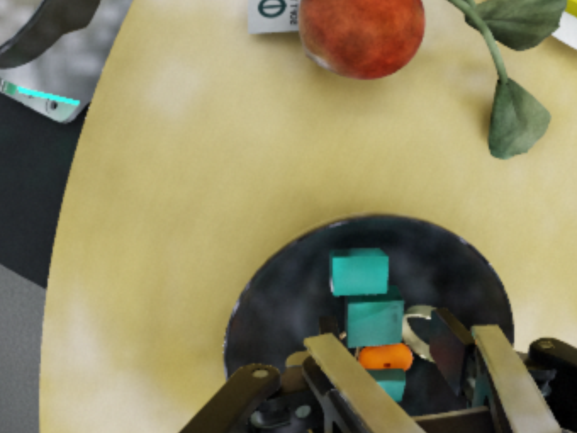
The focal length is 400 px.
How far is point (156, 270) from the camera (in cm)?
26.0
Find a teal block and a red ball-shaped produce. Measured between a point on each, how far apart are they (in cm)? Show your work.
Teal block: pixel (362, 270), depth ≈ 23.6 cm
Red ball-shaped produce: pixel (338, 26), depth ≈ 17.2 cm
Difference in the image plane ≈ 12.2 cm
Depth difference = 23.6 - 17.2 = 6.4 cm
Total distance = √(difference in the image plane² + depth difference²) = √(12.2² + 6.4²) = 13.8 cm
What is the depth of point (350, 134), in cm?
25.1
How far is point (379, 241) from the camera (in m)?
0.26
